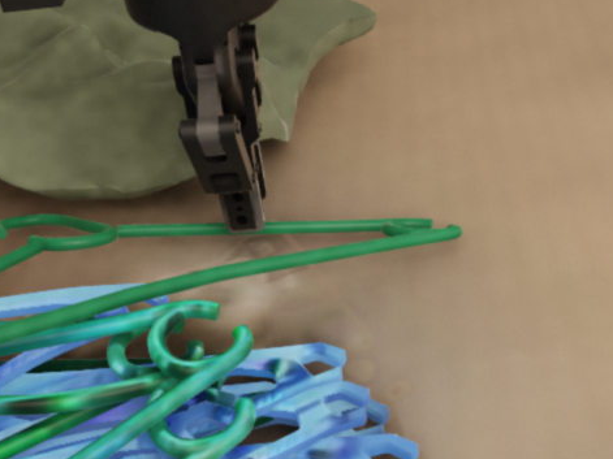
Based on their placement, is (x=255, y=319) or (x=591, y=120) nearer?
(x=255, y=319)

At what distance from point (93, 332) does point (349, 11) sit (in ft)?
1.388

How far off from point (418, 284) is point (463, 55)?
0.327 meters

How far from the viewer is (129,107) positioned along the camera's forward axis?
20.18 inches

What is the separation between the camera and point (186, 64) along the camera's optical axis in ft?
1.116

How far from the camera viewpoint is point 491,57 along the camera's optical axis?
2.189 feet

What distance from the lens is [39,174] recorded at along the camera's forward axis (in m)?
0.479

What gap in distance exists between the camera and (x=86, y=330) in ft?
1.045

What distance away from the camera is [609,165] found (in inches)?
19.96

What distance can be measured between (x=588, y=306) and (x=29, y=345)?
0.276 m

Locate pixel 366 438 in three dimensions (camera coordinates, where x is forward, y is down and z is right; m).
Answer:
(0.308, 0.088, 0.025)

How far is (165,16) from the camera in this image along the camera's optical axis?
0.329 m

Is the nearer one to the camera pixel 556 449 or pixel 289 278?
pixel 556 449

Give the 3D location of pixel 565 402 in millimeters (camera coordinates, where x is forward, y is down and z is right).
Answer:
(339, 79, 118)

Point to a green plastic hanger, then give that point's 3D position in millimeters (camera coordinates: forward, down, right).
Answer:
(415, 232), at (427, 2, 62)

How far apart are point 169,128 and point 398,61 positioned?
275mm

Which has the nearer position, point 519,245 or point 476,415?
point 476,415

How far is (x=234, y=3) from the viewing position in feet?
1.077
